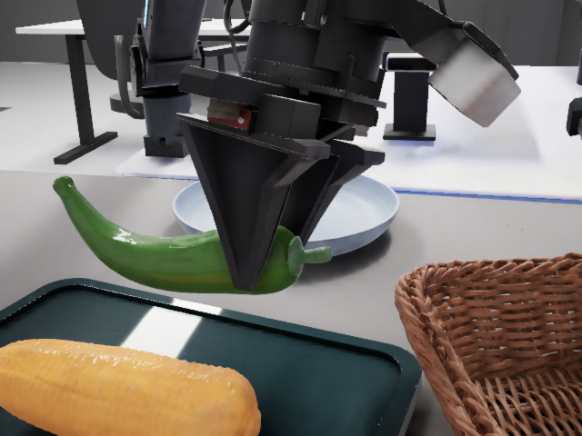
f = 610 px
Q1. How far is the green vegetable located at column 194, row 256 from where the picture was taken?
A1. In this image, the depth of the green vegetable located at column 194, row 256 is roughly 30.0 cm.

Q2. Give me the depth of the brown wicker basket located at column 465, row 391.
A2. The camera sees the brown wicker basket located at column 465, row 391 at a depth of 23.8 cm.

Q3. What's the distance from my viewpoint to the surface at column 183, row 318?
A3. Relative to the camera, the surface at column 183, row 318 sits at a depth of 39.6 cm.

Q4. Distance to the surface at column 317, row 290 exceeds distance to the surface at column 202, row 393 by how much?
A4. Seen from the camera, the surface at column 317, row 290 lies further off than the surface at column 202, row 393 by about 18.3 cm.

